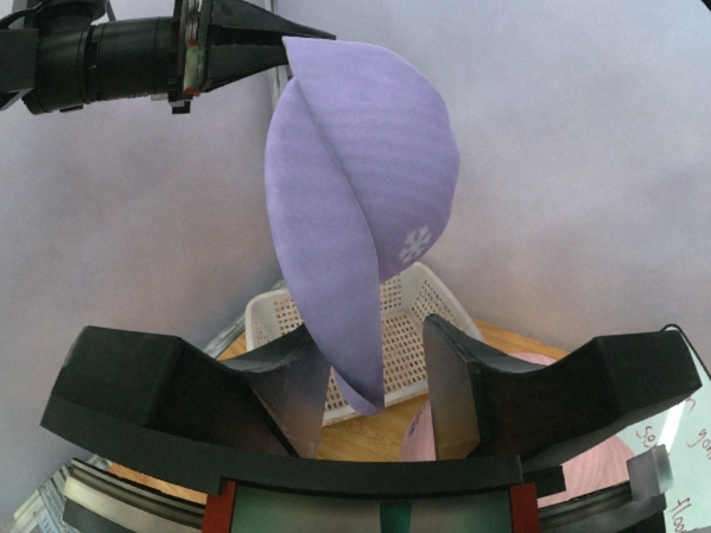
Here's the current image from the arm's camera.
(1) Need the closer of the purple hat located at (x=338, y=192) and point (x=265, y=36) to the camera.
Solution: Should be the purple hat located at (x=338, y=192).
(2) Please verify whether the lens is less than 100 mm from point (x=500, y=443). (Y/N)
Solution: Y
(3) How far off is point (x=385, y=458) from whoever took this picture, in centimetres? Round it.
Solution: It's roughly 44 cm from the lens.
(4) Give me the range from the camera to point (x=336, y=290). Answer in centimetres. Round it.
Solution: Approximately 10 cm.
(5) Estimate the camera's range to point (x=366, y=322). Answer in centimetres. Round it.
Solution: Approximately 12 cm.
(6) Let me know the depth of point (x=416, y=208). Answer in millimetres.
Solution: Maybe 155 mm.
